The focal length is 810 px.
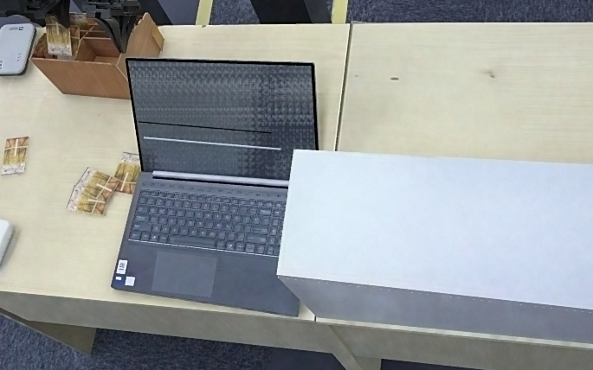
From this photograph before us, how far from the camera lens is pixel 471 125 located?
4.836 ft

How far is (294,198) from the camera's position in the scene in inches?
47.59

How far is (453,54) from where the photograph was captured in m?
1.54

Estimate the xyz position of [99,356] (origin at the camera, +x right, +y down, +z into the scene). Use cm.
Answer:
(-54.9, 47.9, 226.1)

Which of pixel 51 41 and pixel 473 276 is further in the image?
pixel 51 41

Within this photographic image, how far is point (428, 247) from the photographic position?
1137 millimetres

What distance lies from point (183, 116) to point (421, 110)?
1.448ft

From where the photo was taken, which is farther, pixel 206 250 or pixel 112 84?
pixel 112 84

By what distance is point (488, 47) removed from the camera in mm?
1528

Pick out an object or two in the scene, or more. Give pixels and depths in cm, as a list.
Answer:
- welcome card (20,149): 166.5 cm
- white rounded slab (15,47): 174.6 cm
- dark gray laptop (174,232): 150.0 cm

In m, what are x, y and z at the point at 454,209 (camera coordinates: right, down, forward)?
(0.221, 0.034, 1.150)

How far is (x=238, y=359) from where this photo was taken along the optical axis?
2175 millimetres

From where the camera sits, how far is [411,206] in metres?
1.17

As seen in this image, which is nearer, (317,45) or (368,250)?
(368,250)

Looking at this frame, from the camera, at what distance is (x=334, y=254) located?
3.812 feet

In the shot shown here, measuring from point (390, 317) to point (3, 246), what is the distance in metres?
0.78

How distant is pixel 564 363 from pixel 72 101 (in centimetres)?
109.3

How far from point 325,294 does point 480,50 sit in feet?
1.95
